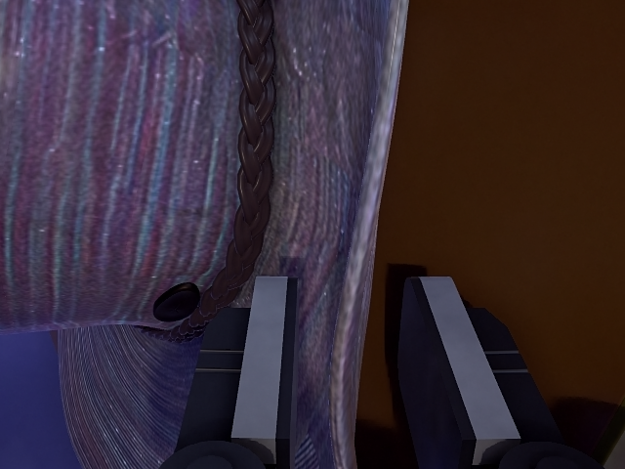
Q1. From the camera's viewpoint, is the point at column 145, row 156 closer in than the point at column 139, row 334?
A1. Yep.

Q2. What's the distance from my viewpoint to the point at column 386, row 159? Report lengths in cm.
A2. 8.8

Q3. How much distance separates the camera from the point at column 70, row 200? Report lengths in cm.
A3. 15.0

Q4. Given the point at column 92, row 261 and the point at column 102, row 367, return the one closer to the camera.
A4. point at column 92, row 261

Q5. How far does the camera sit from the point at column 59, row 452? Report lengths in cm.
A5. 37.8

